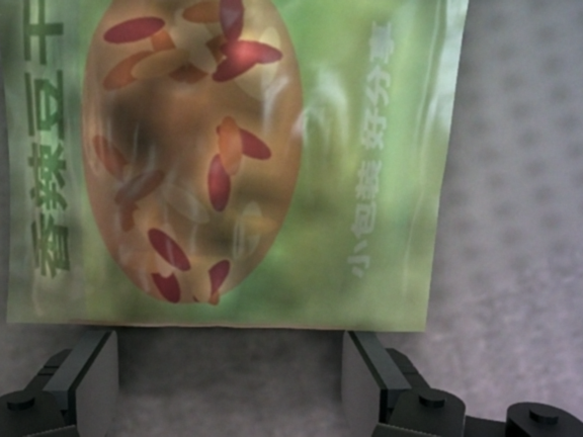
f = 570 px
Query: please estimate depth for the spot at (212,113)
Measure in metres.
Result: about 0.125 meters
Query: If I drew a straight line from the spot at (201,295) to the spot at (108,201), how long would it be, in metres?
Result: about 0.031 meters
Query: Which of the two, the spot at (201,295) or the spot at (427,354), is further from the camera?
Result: the spot at (427,354)
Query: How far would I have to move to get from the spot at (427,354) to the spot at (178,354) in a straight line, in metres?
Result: about 0.068 meters
